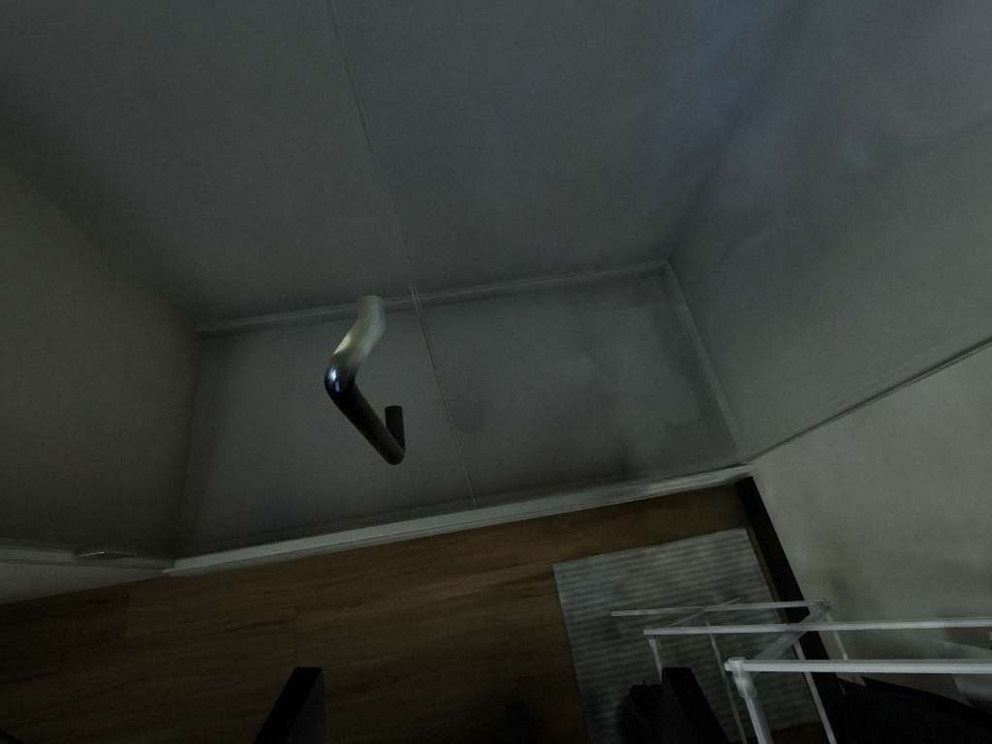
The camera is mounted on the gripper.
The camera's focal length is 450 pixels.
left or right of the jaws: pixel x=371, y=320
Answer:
Left
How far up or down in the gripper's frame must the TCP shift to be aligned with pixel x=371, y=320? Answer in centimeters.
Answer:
9.3 centimeters up
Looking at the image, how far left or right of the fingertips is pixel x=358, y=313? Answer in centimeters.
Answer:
9.2 centimeters to the left
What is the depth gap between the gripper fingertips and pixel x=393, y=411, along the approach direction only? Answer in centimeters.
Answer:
Approx. 35.3 centimeters
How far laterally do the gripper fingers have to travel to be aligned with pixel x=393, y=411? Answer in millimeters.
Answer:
108 millimeters to the left
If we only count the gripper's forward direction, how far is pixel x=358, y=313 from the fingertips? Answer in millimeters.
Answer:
Approx. 191 millimeters
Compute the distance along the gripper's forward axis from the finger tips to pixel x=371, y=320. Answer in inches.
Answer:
Approx. 7.2 inches
